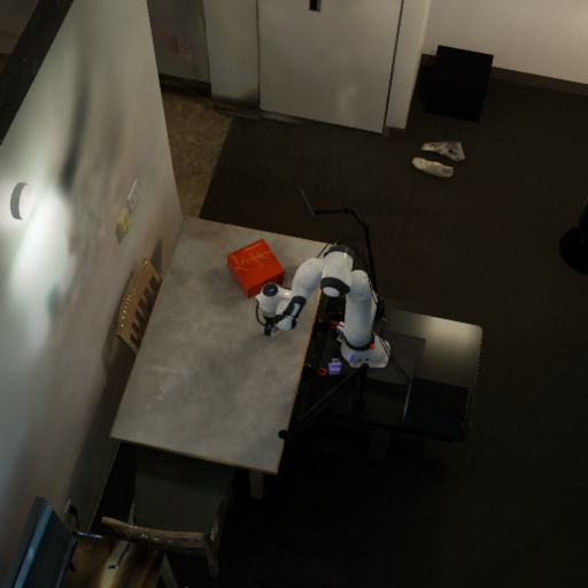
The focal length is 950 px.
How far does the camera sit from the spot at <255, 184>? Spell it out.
five hundred seventy-nine centimetres

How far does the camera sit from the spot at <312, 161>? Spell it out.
five hundred eighty-eight centimetres

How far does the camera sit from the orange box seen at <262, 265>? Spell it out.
four hundred forty-nine centimetres

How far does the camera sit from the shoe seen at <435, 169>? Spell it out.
five hundred seventy-nine centimetres

